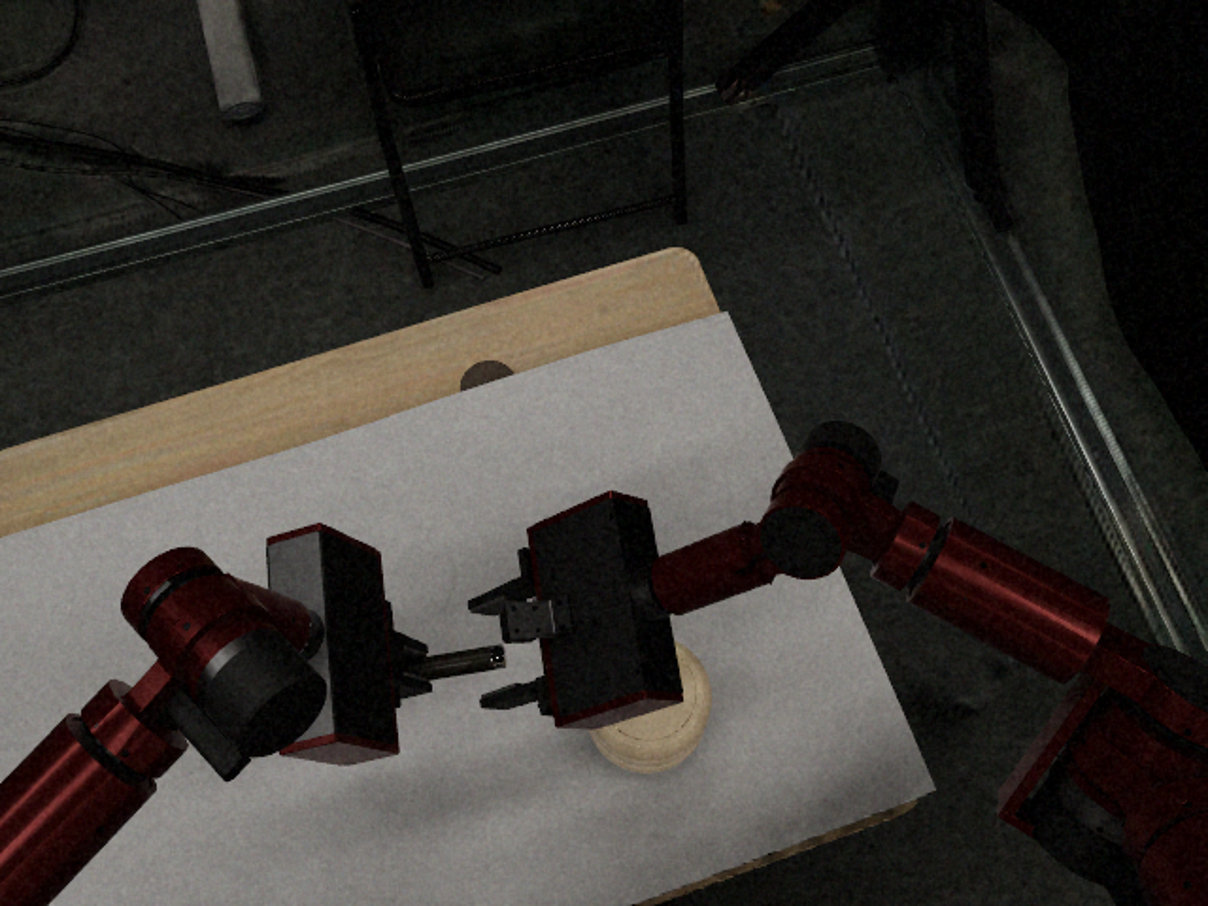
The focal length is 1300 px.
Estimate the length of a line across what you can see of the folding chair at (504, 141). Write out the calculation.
Actual size ≈ 44.4 cm
Edge pixels: (381, 144), (684, 137)
Size in the image = √((684 - 381)² + (144 - 137)²) = 303 px
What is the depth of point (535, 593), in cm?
98.5
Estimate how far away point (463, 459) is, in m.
1.23
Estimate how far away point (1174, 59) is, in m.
1.70
